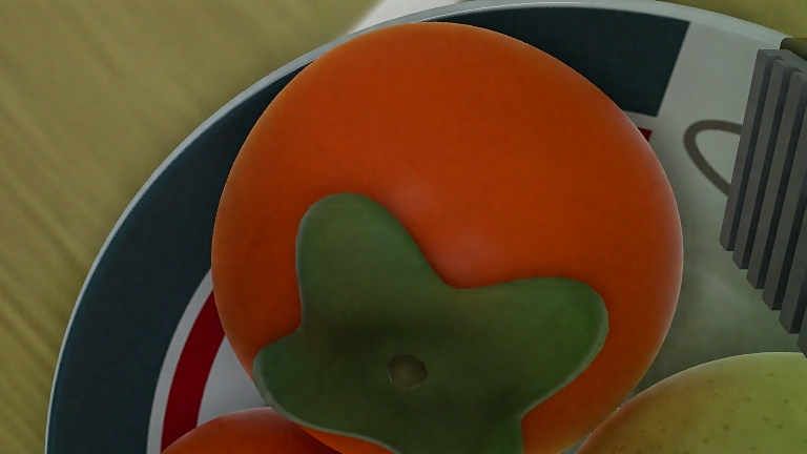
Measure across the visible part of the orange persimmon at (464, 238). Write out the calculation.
True span ≈ 6.7 cm
Edges: (212, 238), (682, 238)
Span in pixels = 682 − 212 = 470 px
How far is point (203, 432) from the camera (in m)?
0.158
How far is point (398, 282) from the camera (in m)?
0.112
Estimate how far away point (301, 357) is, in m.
0.122
